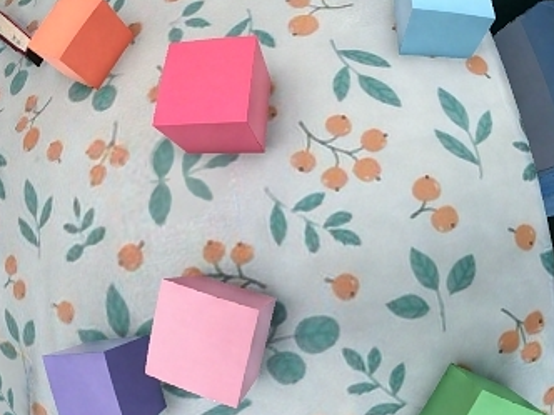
The camera depth at the purple cube near (95, 379) is 22.2 centimetres.
From the viewpoint of this photo, the orange cube near (65, 32) is 27.5 centimetres away.
For the surface at (466, 44) versus the pink cube near (209, 315), closer to the camera is the pink cube near (209, 315).
From where the picture was taken, the blue cube near (454, 24) is about 23.9 centimetres away.
The surface at (264, 185) sits 29.6 centimetres from the camera.
